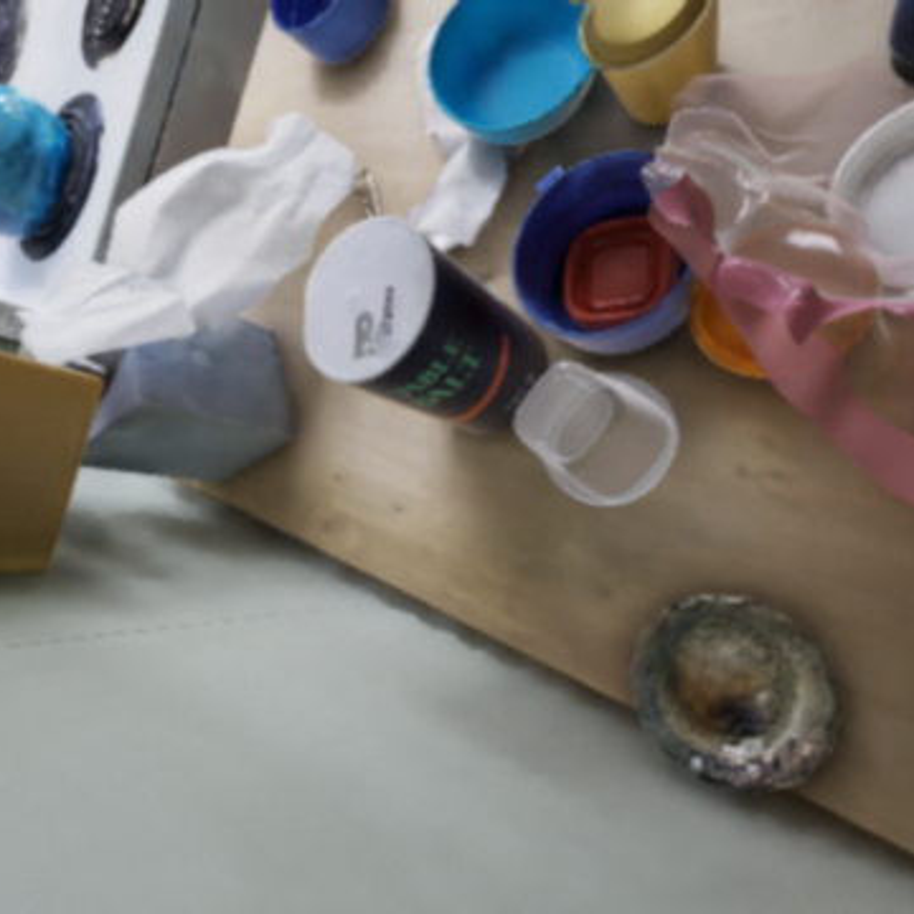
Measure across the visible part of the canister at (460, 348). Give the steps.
Actual size ≈ 7.8 cm
Opposite edges: (428, 416), (489, 291)
Apparent size = sqrt((489 - 428)^2 + (416 - 291)^2) = 139 px
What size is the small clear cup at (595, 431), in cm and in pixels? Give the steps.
Actual size ≈ 7.7 cm
Opposite edges: (551, 476), (644, 383)
Apparent size = sqrt((644 - 551)^2 + (476 - 383)^2) = 132 px
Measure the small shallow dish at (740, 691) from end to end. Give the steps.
Actual size ≈ 9.2 cm
Opposite edges: (670, 758), (802, 627)
Apparent size = sqrt((802 - 670)^2 + (758 - 627)^2) = 186 px
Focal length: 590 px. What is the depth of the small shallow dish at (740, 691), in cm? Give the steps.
Distance from the camera = focal length * actual size / apparent size = 590 * 9.2 / 186 = 29.2 cm
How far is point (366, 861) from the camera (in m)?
0.175
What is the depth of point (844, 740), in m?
0.279
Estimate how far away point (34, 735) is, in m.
0.187
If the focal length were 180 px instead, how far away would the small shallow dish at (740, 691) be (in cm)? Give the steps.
Distance from the camera = focal length * actual size / apparent size = 180 * 9.2 / 186 = 8.9 cm
